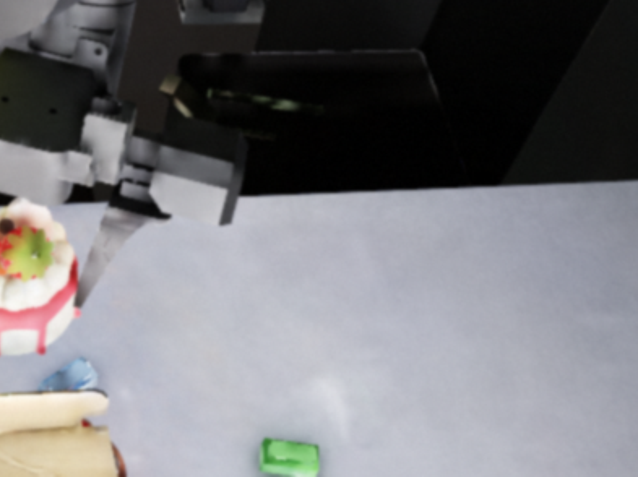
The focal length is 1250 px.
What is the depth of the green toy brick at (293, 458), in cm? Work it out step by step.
Physical size ≈ 3.2 cm
Opposite edges: (259, 454), (317, 462)
Apparent size = √((317 − 259)² + (462 − 454)²) = 59 px
Distance = focal length × physical size / apparent size = 1250 × 3.2 / 59 = 67.8 cm
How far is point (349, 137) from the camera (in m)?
1.149
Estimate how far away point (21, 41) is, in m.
0.529
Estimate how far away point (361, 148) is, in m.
1.143
